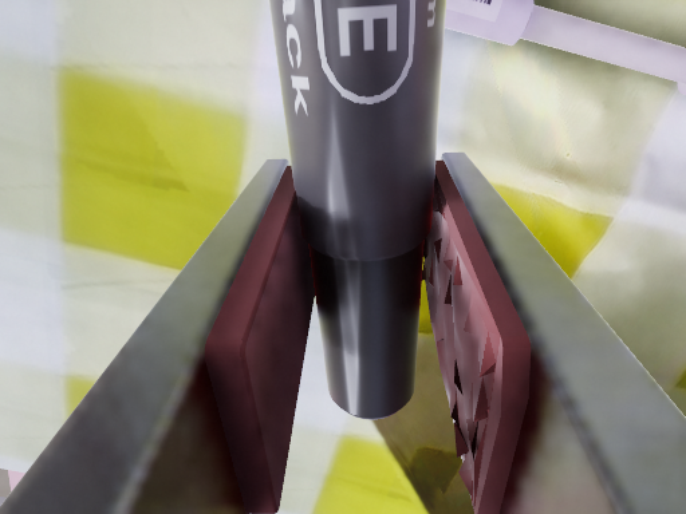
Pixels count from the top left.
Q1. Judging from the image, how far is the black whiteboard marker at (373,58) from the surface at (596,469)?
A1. ~0.039 metres.

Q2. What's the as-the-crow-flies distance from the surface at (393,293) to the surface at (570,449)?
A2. ~0.037 metres.

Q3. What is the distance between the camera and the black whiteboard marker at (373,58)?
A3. ~0.045 metres.

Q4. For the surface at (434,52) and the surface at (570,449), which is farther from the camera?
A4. The surface at (434,52).

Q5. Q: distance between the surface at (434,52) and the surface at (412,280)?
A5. ~0.029 metres.

